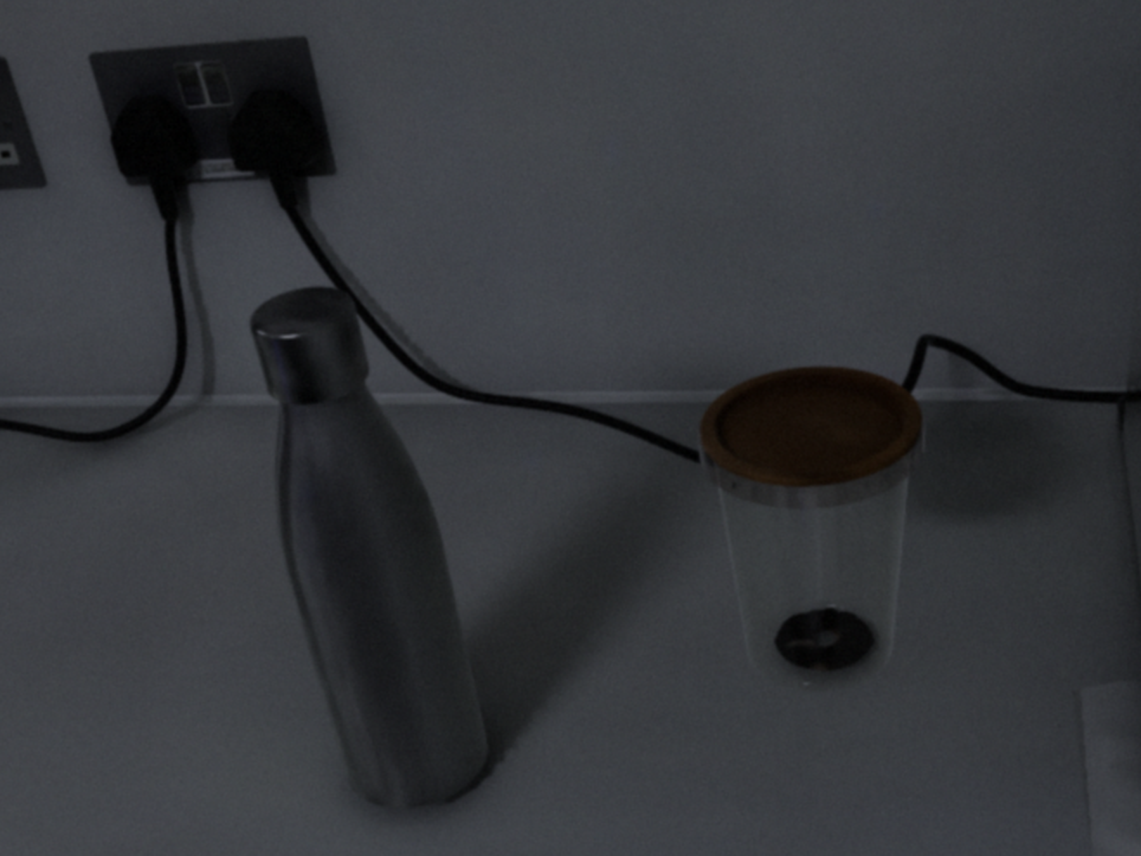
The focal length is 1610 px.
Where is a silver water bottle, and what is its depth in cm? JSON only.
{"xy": [376, 529], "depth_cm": 67.6}
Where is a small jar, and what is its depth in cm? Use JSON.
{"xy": [844, 595], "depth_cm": 75.1}
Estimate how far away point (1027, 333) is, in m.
0.96
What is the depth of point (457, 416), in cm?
106.7
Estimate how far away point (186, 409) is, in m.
1.13
